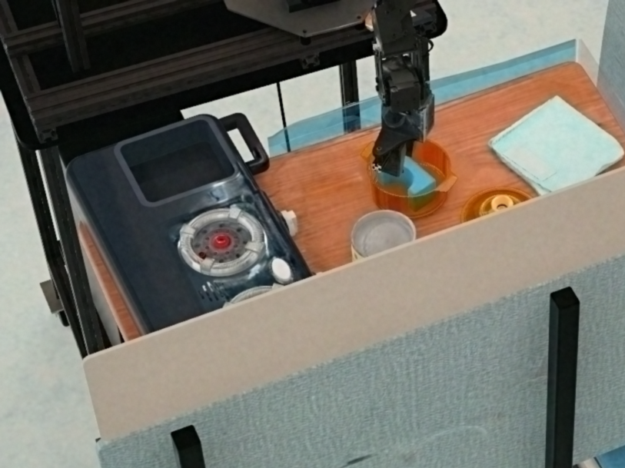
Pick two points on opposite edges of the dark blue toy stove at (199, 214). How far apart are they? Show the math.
True span ≈ 18.4 cm
Edge pixels: (96, 251), (265, 191)
Span in the image = sqrt((265 - 96)^2 + (251 - 191)^2) = 179 px
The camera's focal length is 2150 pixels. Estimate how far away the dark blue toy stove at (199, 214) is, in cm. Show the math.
Depth = focal length * true span / span in the image = 2150 * 18.4 / 179 = 221.0 cm
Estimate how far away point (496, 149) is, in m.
2.331
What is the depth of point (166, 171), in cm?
230.8
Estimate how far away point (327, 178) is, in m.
2.316
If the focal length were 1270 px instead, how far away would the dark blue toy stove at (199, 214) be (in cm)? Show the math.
Depth = focal length * true span / span in the image = 1270 * 18.4 / 179 = 130.5 cm
